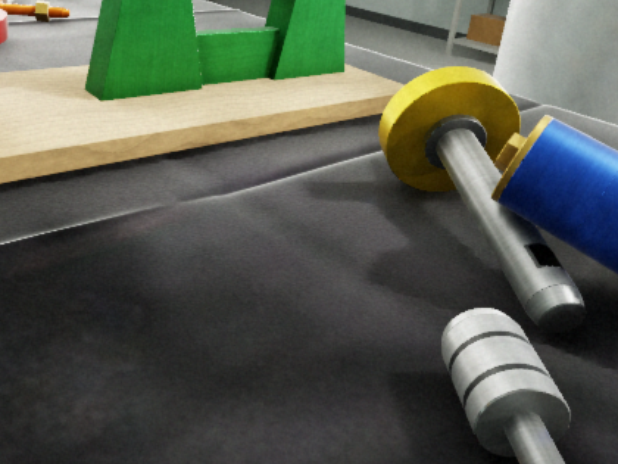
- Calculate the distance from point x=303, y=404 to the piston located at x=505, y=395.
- 40 mm
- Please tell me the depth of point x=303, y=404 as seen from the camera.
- 136 mm
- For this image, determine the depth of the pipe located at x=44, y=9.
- 405 mm
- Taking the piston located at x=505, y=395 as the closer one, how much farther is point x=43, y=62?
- 203 mm
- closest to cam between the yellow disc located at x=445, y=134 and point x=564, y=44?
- The yellow disc located at x=445, y=134
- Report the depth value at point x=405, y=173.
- 231 mm
